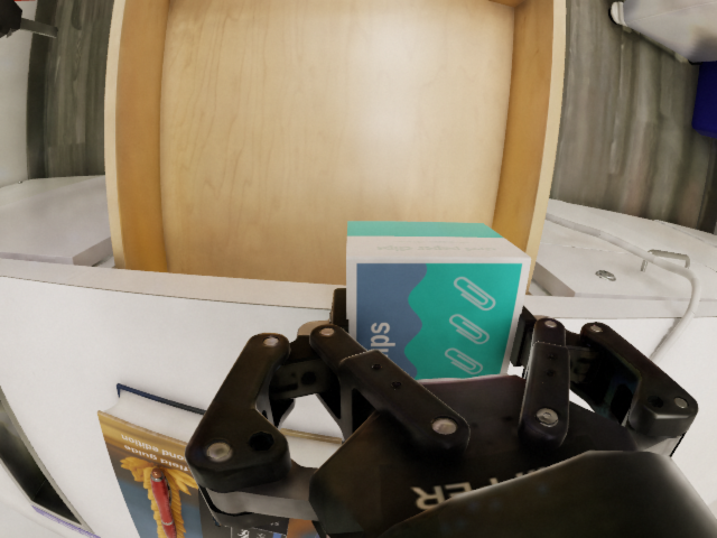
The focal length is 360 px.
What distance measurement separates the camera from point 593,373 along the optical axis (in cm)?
11.4

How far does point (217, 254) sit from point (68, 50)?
4.079 ft

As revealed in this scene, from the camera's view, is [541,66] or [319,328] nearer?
[319,328]

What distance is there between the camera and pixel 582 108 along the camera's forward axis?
954mm

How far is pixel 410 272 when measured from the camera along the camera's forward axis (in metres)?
0.13

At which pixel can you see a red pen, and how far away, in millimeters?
(166, 518), 226 millimeters

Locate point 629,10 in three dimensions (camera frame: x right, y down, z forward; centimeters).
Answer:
(90.5, -86.4, 73.8)

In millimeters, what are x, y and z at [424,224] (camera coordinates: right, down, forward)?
(31, -21, 169)

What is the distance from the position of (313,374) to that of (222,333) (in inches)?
5.10

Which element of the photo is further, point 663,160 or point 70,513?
point 663,160

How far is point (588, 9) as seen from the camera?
32.33 inches

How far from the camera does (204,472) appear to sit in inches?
2.49

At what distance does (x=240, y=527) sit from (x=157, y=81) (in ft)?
1.23

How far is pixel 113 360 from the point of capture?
230 millimetres

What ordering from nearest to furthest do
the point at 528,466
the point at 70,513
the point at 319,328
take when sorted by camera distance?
the point at 528,466, the point at 319,328, the point at 70,513

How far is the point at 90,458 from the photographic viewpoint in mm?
280

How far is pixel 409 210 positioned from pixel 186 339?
23.8 cm

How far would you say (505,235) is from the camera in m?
0.33
